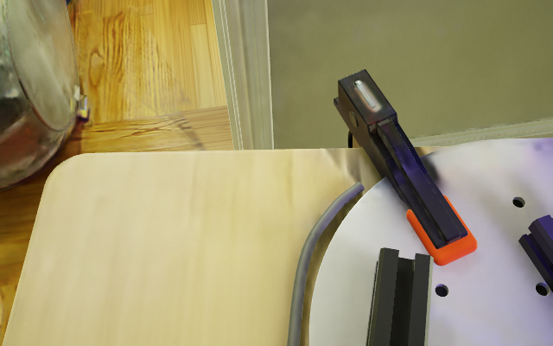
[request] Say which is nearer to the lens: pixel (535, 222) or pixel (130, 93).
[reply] pixel (535, 222)
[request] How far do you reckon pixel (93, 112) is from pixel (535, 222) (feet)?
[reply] 4.5 ft
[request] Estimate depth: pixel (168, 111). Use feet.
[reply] 4.7 ft
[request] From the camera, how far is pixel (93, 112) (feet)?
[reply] 4.7 ft
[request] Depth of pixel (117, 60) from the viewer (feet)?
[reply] 5.1 ft
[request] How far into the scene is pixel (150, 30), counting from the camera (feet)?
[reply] 5.3 ft
